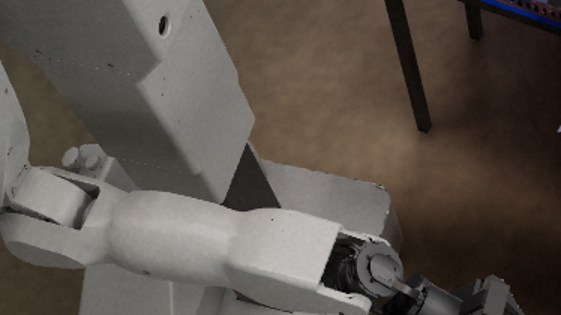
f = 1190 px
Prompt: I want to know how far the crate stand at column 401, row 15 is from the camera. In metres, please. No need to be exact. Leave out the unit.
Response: 2.4

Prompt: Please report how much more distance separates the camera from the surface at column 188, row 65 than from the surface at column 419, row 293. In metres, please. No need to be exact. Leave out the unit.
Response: 0.3

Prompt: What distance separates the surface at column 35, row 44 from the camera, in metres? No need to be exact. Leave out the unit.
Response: 1.5

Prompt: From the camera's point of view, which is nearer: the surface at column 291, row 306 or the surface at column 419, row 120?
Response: surface at column 291, row 306

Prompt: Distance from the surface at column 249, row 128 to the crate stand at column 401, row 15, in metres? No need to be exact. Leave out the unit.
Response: 0.6

